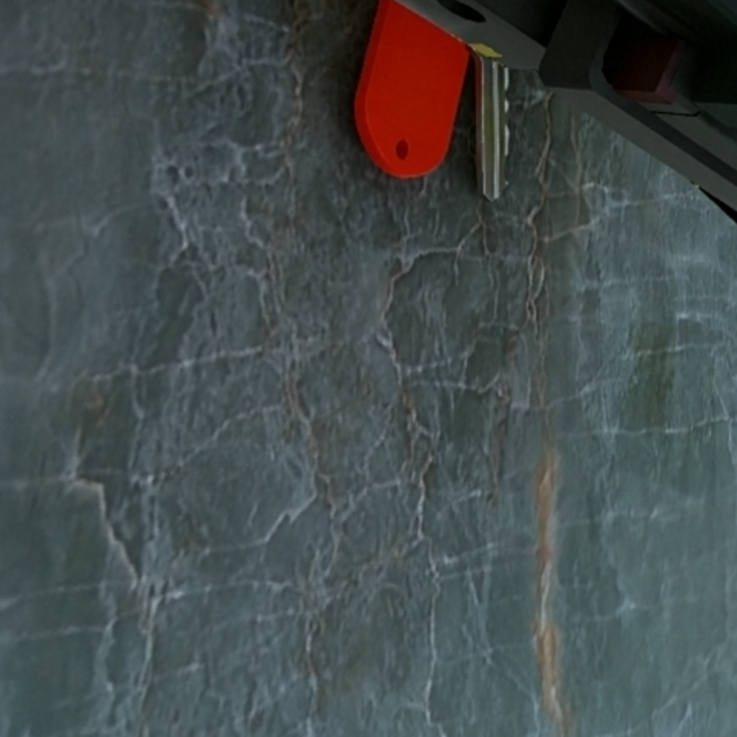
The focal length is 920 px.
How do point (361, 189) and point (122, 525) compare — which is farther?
point (361, 189)

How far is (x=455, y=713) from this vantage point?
17.5cm

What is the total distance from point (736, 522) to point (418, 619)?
0.323 ft

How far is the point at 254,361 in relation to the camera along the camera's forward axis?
15.0cm

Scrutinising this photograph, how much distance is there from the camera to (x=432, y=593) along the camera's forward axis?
0.564 ft

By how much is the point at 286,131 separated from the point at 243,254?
0.02 metres

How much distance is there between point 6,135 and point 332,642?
0.10 meters

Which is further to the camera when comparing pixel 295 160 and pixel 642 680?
pixel 642 680

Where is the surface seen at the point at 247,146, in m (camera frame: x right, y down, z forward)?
(-0.020, -0.036, 0.149)

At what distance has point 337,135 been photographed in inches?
6.24

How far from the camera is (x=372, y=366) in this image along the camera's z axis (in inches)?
6.43

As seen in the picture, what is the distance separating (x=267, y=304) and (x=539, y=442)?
0.223 ft

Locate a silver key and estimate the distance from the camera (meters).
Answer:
(495,114), 0.175 meters

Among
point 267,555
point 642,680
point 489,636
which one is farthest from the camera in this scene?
point 642,680

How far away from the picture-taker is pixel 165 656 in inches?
5.60

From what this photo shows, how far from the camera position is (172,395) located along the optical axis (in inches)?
5.60

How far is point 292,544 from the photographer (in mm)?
155

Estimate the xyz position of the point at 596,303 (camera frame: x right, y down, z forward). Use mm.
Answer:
(49, -14, 196)
